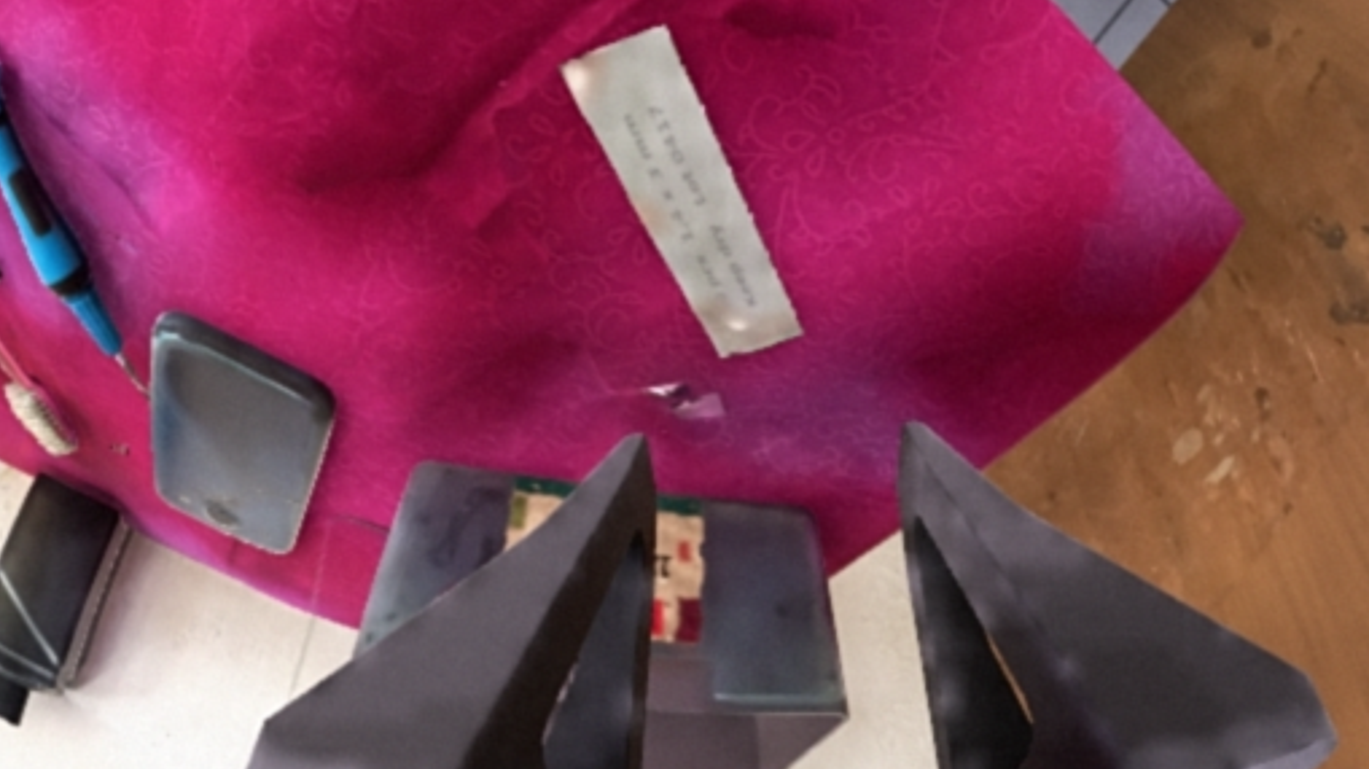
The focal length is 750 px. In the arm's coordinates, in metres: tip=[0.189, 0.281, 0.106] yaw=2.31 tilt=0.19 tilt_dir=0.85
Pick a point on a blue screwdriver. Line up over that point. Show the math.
Blue screwdriver: pixel (14, 165)
Where the gripper would land: (758, 216)
Error right in the picture ≈ -0.195 m
Error up in the picture ≈ 0.050 m
Picture right, in the arm's axes = (cos(yaw), sin(yaw)) = (cos(2.31), sin(2.31)) = (-0.674, 0.739)
Picture up, in the arm's axes = (-sin(yaw), cos(yaw)) = (-0.739, -0.674)
Move = error right * picture right + error up * picture up = -0.195 * (-0.674, 0.739) + 0.050 * (-0.739, -0.674) = (0.094, -0.178) m
New position = tip + move = (0.189, 0.281) + (0.094, -0.178) = (0.283, 0.103) m
Distance to move = sqrt(0.094^2 + (-0.178)^2) = 0.201 m
Lined up before moving (within 0.02 m)? 0.201 >= 0.02, so no
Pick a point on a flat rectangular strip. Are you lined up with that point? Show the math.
Flat rectangular strip: pixel (724, 275)
Where the gripper would land: (758, 216)
Error right in the picture ≈ -0.009 m
Error up in the picture ≈ -0.014 m
Picture right, in the arm's axes = (cos(yaw), sin(yaw)) = (cos(2.31), sin(2.31)) = (-0.674, 0.739)
Picture up, in the arm's axes = (-sin(yaw), cos(yaw)) = (-0.739, -0.674)
Move = error right * picture right + error up * picture up = -0.009 * (-0.674, 0.739) + (-0.014) * (-0.739, -0.674) = (0.016, 0.003) m
New position = tip + move = (0.189, 0.281) + (0.016, 0.003) = (0.205, 0.284) m
Distance to move = sqrt(0.016^2 + 0.003^2) = 0.016 m
Lined up (within 0.02 m)? 0.016 < 0.02, so yes
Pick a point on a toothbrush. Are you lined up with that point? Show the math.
Toothbrush: pixel (33, 391)
Where the gripper would land: (758, 216)
Error right in the picture ≈ -0.276 m
Error up in the picture ≈ -0.038 m
Picture right, in the arm's axes = (cos(yaw), sin(yaw)) = (cos(2.31), sin(2.31)) = (-0.674, 0.739)
Picture up, in the arm's axes = (-sin(yaw), cos(yaw)) = (-0.739, -0.674)
Move = error right * picture right + error up * picture up = -0.276 * (-0.674, 0.739) + (-0.038) * (-0.739, -0.674) = (0.214, -0.178) m
New position = tip + move = (0.189, 0.281) + (0.214, -0.178) = (0.403, 0.103) m
Distance to move = sqrt(0.214^2 + (-0.178)^2) = 0.278 m
Lined up (within 0.02 m)? 0.278 >= 0.02, so no
